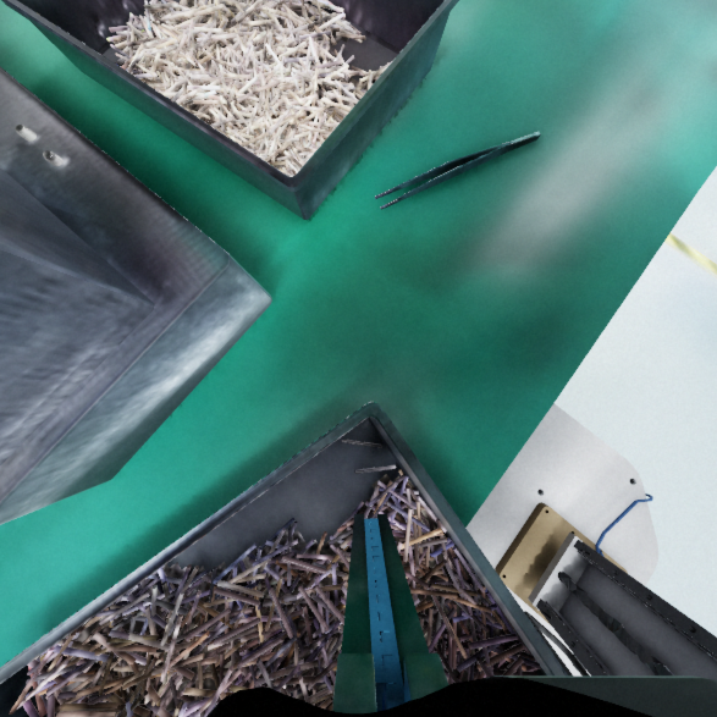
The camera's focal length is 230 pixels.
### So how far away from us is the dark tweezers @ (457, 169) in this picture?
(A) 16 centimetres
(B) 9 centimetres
A

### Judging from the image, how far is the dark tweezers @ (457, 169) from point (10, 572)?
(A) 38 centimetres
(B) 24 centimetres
A

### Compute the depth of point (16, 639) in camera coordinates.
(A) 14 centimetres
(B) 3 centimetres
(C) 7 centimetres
A

